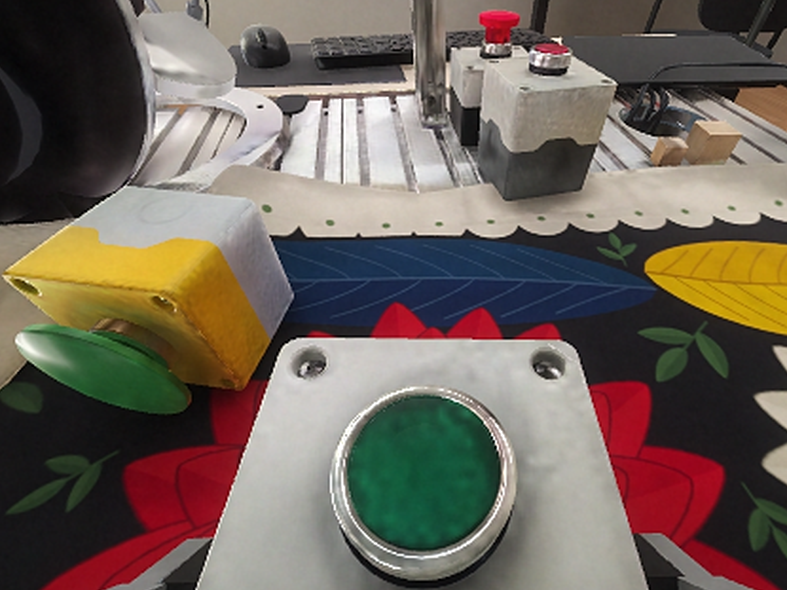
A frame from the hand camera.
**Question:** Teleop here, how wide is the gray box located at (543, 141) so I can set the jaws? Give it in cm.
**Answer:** Around 9.8 cm, I'd say.

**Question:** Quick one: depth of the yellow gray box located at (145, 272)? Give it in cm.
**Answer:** That's 13.8 cm.

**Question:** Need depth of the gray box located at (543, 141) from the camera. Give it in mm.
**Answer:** Maybe 270 mm.

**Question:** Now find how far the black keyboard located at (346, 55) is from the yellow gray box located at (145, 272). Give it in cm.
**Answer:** Around 49.1 cm, point to point.

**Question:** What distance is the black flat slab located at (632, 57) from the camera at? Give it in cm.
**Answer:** I'd say 50.5 cm.

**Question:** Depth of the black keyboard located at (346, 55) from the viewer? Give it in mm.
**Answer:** The camera is 492 mm from the black keyboard located at (346, 55).

